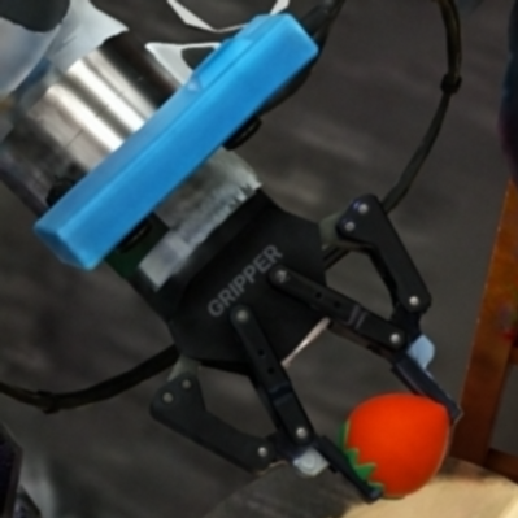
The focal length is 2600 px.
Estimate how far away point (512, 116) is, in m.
1.640
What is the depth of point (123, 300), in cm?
239.6
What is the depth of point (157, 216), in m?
1.119
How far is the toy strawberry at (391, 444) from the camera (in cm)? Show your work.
True span ≈ 4.7 cm
Edge pixels: (359, 476), (436, 403)
Span in the image = √((436 - 359)² + (476 - 403)²) = 106 px
Distance from the camera = focal length × true span / span in the image = 2600 × 4.7 / 106 = 115.3 cm
